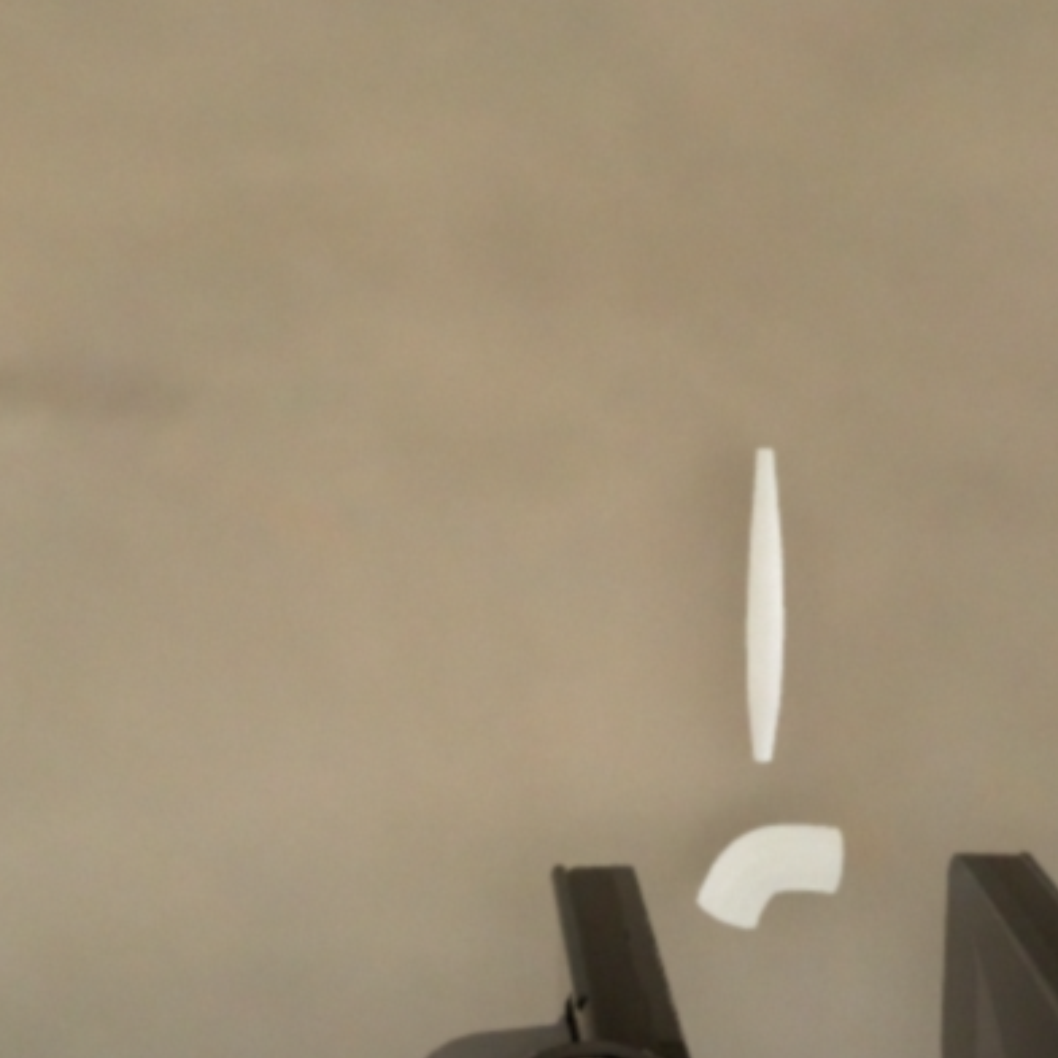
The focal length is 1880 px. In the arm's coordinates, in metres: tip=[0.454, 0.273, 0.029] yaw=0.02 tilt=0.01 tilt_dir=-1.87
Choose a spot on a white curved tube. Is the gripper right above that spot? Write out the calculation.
White curved tube: pixel (767, 851)
Where the gripper would land: (762, 907)
Gap right in the picture: about -0.001 m
Gap up in the picture: about 0.006 m
Picture right, in the arm's axes = (cos(yaw), sin(yaw)) = (cos(0.02), sin(0.02)) = (1.000, 0.020)
Picture up, in the arm's axes = (-sin(yaw), cos(yaw)) = (-0.020, 1.000)
Move = gap right * picture right + gap up * picture up = -0.001 * (1.000, 0.020) + 0.006 * (-0.020, 1.000) = (-0.001, 0.006) m
New position = tip + move = (0.454, 0.273) + (-0.001, 0.006) = (0.453, 0.279) m
Length of the move = sqrt((-0.001)^2 + 0.006^2) = 0.006 m
Lined up (within 0.02 m)? 0.006 < 0.02, so yes
